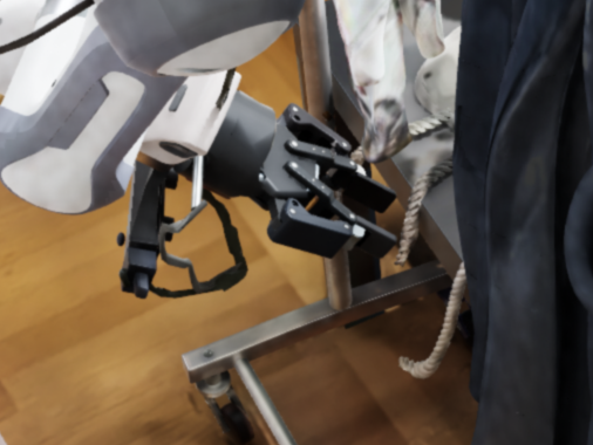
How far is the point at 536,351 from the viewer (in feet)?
4.320

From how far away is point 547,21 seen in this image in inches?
45.14

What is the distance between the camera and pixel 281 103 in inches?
99.16

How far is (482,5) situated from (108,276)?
1.134 meters

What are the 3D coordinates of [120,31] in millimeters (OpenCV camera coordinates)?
(-83, -90, 927)

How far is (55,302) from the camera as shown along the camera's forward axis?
233.3cm

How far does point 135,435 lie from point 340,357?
247 millimetres

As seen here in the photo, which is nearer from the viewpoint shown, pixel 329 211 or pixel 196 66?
pixel 196 66

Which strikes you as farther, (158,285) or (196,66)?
(158,285)

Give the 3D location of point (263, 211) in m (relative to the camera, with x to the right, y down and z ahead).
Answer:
(-0.040, -0.014, 2.399)

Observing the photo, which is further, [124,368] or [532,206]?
[124,368]

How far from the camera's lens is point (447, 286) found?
2178mm

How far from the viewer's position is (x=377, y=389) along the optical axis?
7.242ft

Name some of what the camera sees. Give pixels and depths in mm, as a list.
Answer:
- cord (433, 176): 1783 mm
- metal clothes rack (236, 349): 2114 mm

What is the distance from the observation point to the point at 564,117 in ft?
3.959

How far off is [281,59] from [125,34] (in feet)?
5.425

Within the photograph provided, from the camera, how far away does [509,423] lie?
1386mm

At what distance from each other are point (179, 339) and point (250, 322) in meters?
0.083
